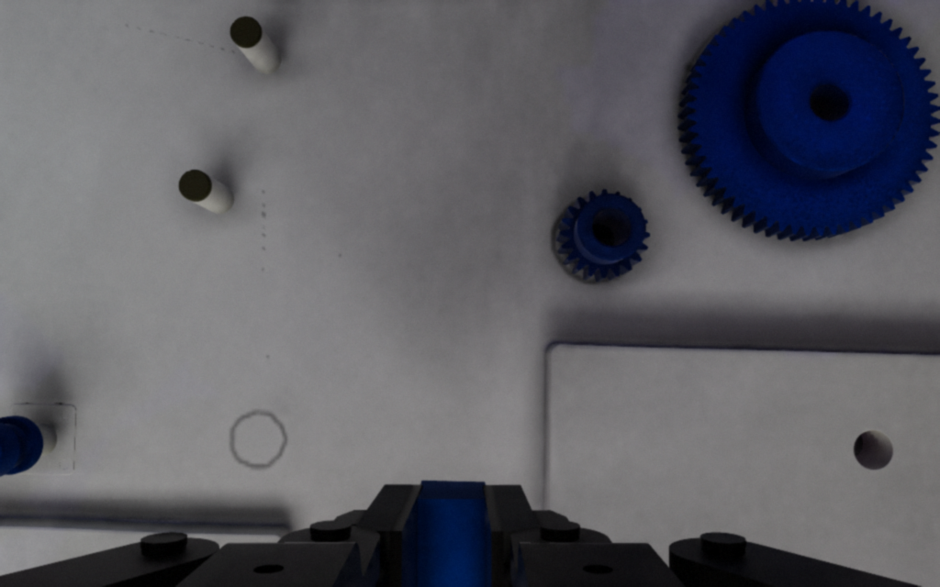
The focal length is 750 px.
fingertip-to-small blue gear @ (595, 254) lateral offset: right: 32 millimetres
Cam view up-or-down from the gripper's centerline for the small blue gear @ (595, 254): up
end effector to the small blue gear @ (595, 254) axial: 43 millimetres
